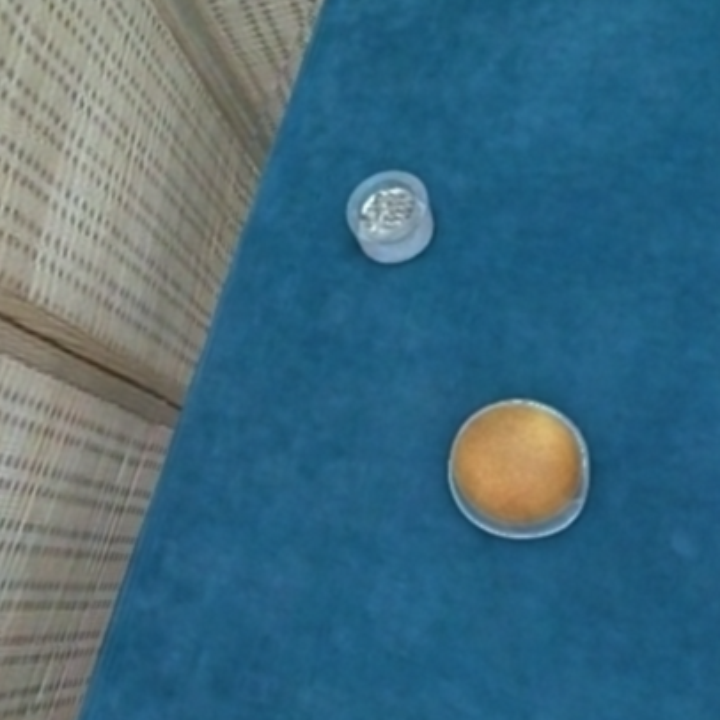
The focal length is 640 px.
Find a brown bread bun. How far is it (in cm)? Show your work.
Pixel: (515, 460)
Opposite edges: (516, 404), (516, 523)
Span in pixels = 523 - 404 = 119 px
Actual span ≈ 7.2 cm
Depth = focal length · actual span / span in pixels = 640 · 7.2 / 119 = 38.7 cm
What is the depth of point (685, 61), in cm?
46.6
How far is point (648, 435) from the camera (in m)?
0.404
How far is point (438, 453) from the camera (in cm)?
44.6
